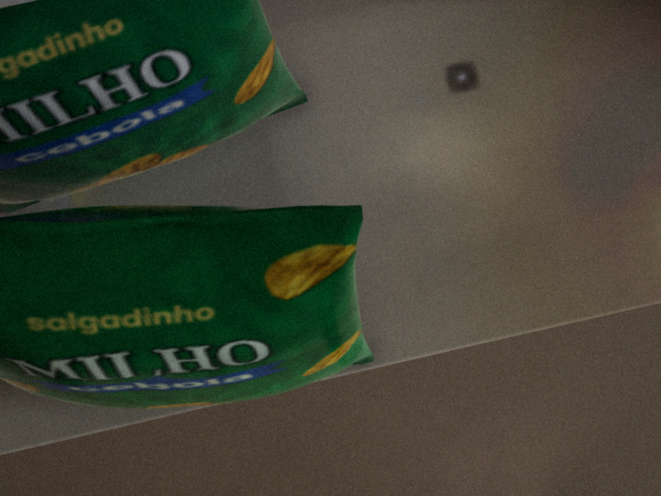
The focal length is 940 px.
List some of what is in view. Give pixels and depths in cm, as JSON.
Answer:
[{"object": "green snack bag", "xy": [214, 305], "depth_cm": 30.8}]

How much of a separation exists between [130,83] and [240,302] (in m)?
0.093

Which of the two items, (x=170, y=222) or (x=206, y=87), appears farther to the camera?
(x=206, y=87)

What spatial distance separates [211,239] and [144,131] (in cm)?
9.8

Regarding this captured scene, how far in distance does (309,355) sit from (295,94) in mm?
150

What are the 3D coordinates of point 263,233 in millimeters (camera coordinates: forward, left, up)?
(294, 21, 4)

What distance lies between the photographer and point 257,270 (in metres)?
0.302

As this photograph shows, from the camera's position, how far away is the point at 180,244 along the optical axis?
29.3 centimetres

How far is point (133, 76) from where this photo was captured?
33.5 cm

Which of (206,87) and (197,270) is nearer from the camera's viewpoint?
(197,270)

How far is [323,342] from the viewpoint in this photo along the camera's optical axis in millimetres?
353

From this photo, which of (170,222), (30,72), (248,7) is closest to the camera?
(170,222)

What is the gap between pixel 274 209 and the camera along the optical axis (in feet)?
0.934

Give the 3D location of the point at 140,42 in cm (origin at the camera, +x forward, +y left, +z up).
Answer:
(32.6, 6.6, 7.1)

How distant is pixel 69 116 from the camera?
340mm

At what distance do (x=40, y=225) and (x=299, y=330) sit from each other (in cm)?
9.9

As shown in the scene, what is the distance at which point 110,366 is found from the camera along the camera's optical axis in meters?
0.322

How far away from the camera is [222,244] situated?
11.60 inches
